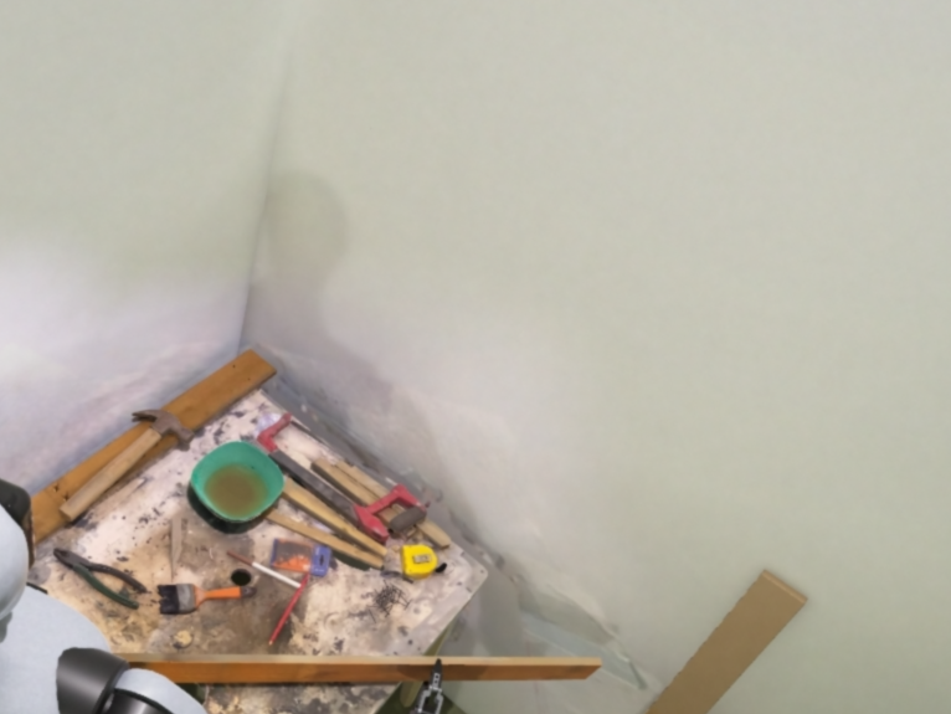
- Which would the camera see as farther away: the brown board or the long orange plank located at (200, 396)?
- the long orange plank
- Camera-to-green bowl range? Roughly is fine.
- 2.1 m
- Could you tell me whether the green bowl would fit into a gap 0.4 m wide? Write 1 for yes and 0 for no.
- 1
